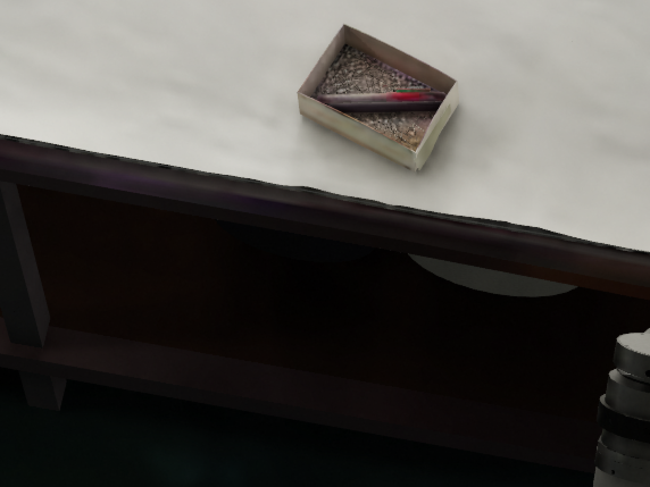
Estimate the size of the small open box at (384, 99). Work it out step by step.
True span ≈ 15.0 cm
Edge pixels: (316, 64), (442, 129)
Apparent span = √((442 − 316)² + (129 − 64)²) = 142 px
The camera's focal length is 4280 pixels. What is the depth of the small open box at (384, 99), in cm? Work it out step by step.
Distance = focal length × true span ÷ apparent span = 4280 × 15.0 ÷ 142 = 452.1 cm
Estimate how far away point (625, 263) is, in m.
4.408
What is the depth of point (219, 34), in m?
4.546
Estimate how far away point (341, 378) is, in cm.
507.7
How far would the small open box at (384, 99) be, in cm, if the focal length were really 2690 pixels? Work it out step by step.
Distance = focal length × true span ÷ apparent span = 2690 × 15.0 ÷ 142 = 284.2 cm
